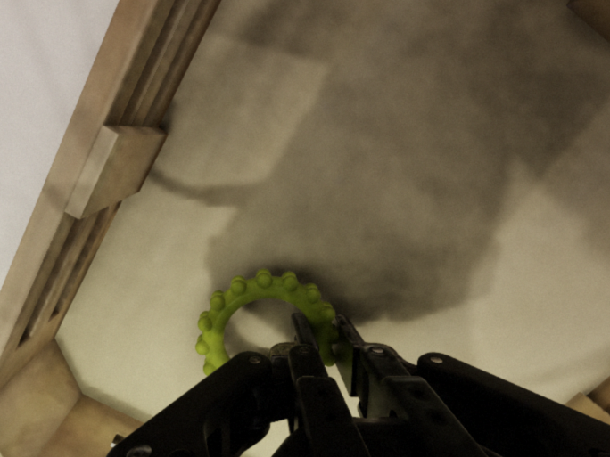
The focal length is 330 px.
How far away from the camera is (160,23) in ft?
0.295

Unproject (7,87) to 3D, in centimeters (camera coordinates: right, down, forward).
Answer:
(-13.0, -6.1, 12.6)

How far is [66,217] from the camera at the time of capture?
0.096 m

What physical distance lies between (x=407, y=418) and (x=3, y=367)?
0.146m

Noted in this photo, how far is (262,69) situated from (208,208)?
0.064 metres

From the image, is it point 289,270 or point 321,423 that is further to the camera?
point 289,270

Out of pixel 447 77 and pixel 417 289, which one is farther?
pixel 417 289

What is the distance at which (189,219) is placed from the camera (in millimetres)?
149

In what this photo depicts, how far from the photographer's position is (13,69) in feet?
0.409

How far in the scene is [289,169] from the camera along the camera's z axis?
14.9 cm

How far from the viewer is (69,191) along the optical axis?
91 millimetres

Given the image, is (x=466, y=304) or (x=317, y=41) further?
(x=466, y=304)

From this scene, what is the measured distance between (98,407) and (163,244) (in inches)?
4.28

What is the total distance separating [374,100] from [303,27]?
0.134 ft

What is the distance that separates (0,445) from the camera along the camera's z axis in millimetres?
115

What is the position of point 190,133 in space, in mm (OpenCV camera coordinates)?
(-52, -42, 139)

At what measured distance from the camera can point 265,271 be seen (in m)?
0.147
